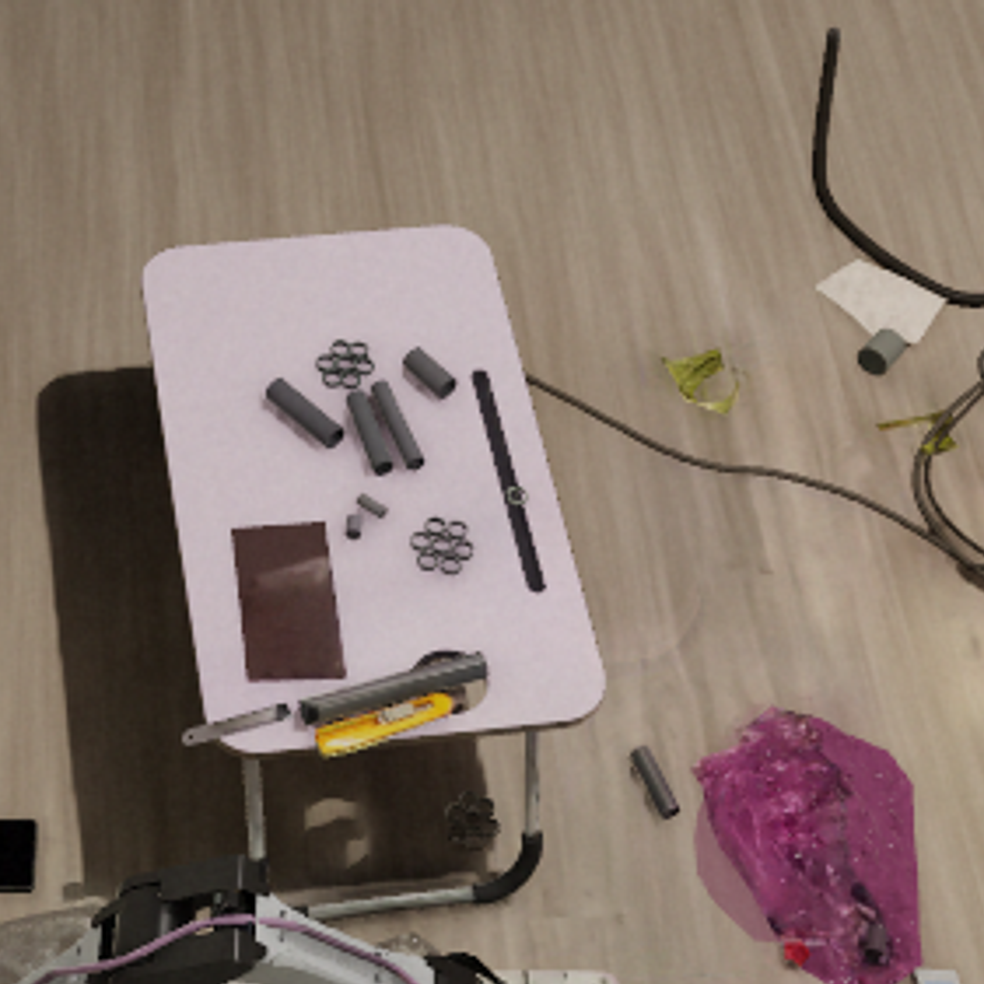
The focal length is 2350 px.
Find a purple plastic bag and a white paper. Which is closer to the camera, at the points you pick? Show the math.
Purple plastic bag: pixel (817, 807), depth ≈ 259.1 cm
White paper: pixel (908, 306), depth ≈ 311.4 cm
Comparison: 259.1 < 311.4
Answer: purple plastic bag
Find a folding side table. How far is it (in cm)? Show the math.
Location: (516, 621)
Edge pixels: (186, 596), (570, 540)
Apparent span = √((570 − 186)² + (596 − 540)²) = 388 px
Real span ≈ 42.2 cm
Depth = focal length × real span / apparent span = 2350 × 42.2 / 388 = 255.6 cm
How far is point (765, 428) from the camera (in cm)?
299.9
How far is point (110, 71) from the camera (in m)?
3.371
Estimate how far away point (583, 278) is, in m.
3.150
